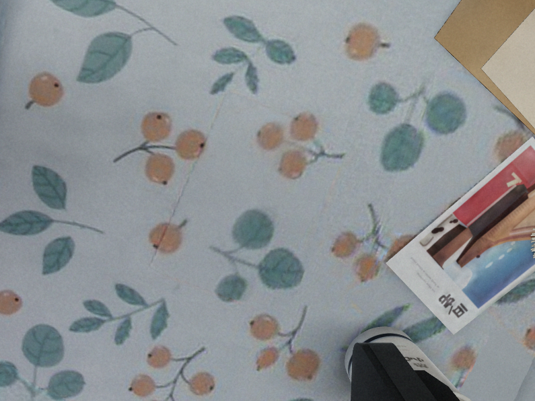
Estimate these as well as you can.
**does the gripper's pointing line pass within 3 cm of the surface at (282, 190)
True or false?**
False

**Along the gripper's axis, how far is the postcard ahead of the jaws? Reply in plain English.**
Around 27 cm forward.

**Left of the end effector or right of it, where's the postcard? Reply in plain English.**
right

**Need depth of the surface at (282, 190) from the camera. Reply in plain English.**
The camera is 36 cm from the surface at (282, 190).

